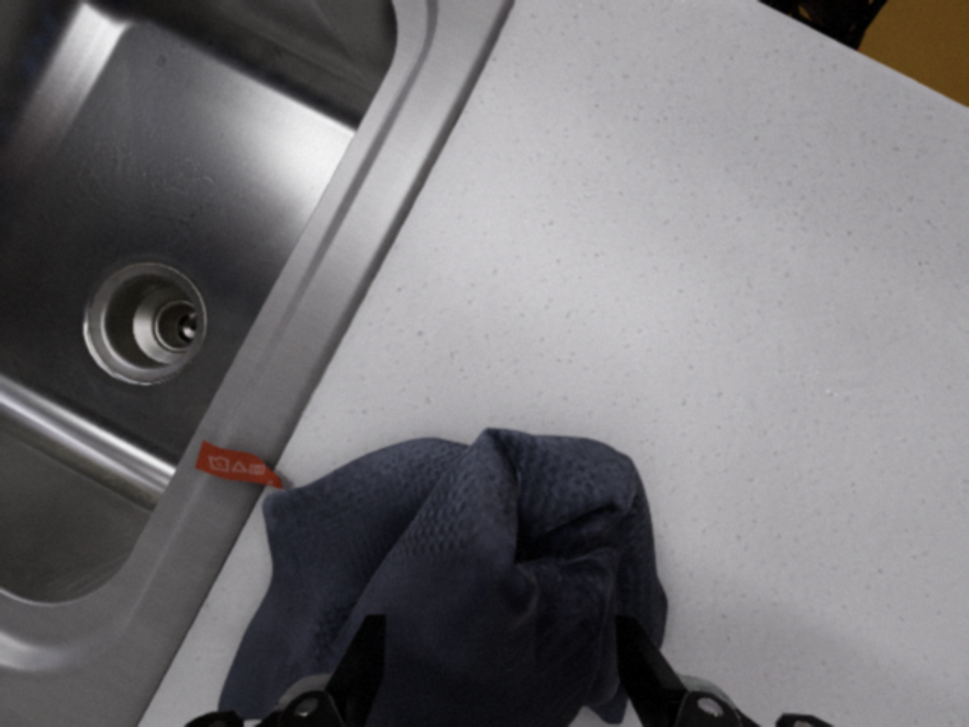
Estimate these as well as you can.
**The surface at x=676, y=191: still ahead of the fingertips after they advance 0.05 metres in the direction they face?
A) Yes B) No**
B) No

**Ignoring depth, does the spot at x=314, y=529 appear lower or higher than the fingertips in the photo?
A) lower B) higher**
B) higher

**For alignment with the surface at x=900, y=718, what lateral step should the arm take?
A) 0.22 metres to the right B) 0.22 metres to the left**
A) 0.22 metres to the right

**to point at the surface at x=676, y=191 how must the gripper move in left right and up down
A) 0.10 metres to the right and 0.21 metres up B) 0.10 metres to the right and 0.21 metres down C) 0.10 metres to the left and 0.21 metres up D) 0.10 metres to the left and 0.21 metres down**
A) 0.10 metres to the right and 0.21 metres up

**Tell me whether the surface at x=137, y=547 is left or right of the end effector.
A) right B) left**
B) left

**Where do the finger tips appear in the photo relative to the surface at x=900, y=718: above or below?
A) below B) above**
B) above

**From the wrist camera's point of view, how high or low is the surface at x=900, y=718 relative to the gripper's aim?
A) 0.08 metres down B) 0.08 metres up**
A) 0.08 metres down

